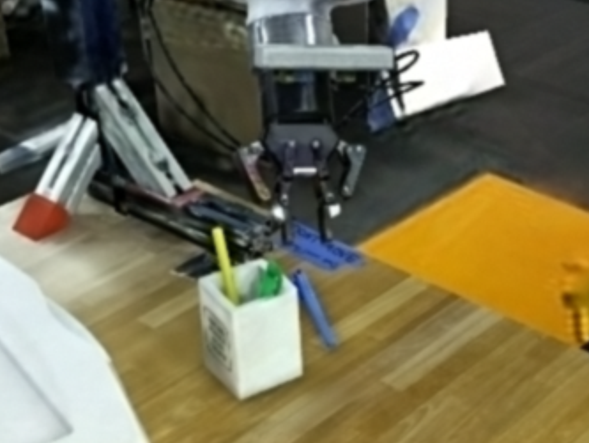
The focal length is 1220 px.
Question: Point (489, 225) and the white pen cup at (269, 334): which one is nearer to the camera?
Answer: white pen cup at (269, 334)

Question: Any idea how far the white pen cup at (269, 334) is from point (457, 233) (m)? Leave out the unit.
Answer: 1.81

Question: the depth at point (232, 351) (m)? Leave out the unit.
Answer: 1.09

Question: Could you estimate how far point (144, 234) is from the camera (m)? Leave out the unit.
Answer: 1.39

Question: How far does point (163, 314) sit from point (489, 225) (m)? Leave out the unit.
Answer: 1.75

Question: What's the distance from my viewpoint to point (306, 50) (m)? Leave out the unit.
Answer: 1.18

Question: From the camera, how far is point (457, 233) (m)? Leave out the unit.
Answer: 2.87

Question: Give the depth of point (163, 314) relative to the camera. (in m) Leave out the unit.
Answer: 1.25

